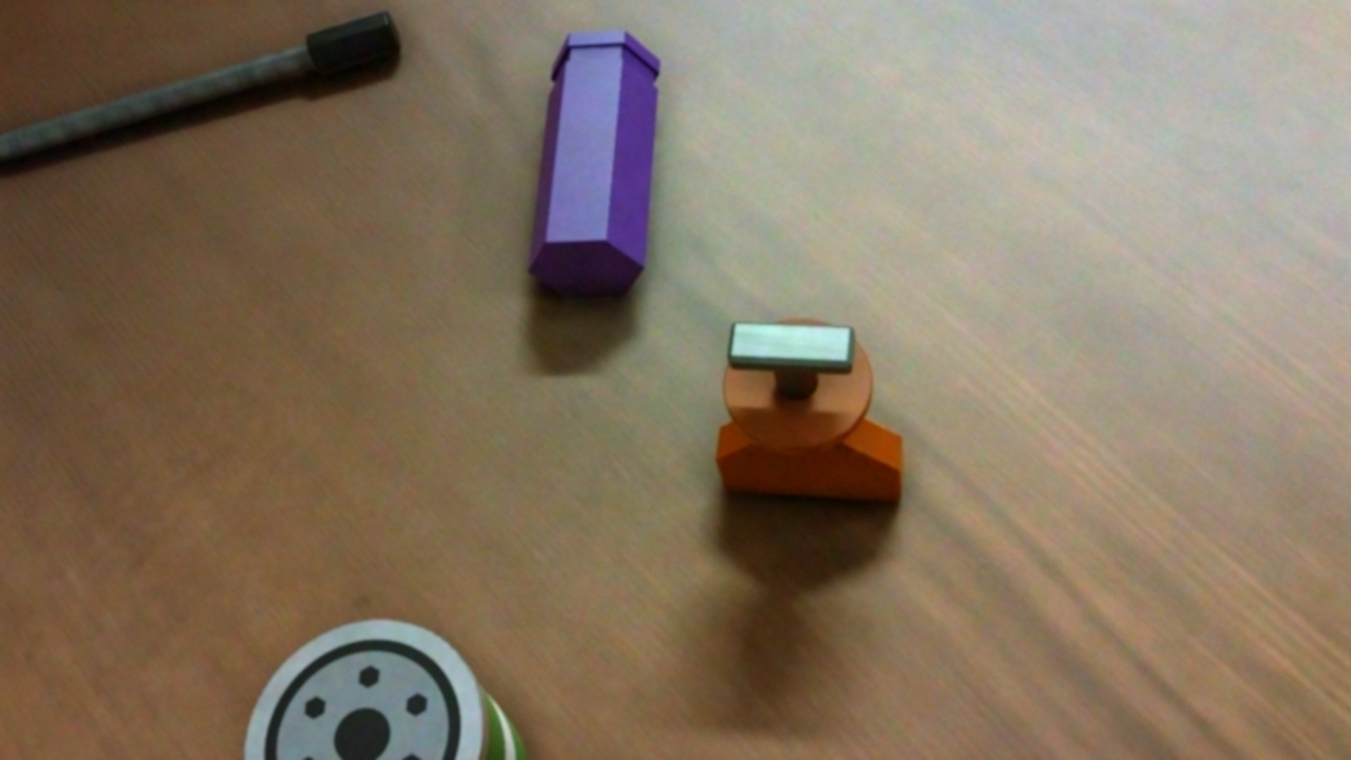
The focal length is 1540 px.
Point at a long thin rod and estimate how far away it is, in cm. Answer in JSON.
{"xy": [363, 41], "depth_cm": 42.1}
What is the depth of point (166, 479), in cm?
37.4
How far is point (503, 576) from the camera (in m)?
0.35
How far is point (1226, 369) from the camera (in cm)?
34.6
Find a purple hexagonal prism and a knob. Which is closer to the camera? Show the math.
Purple hexagonal prism: pixel (591, 112), depth ≈ 37.6 cm
Knob: pixel (815, 380), depth ≈ 30.4 cm
Comparison: 30.4 < 37.6
Answer: knob
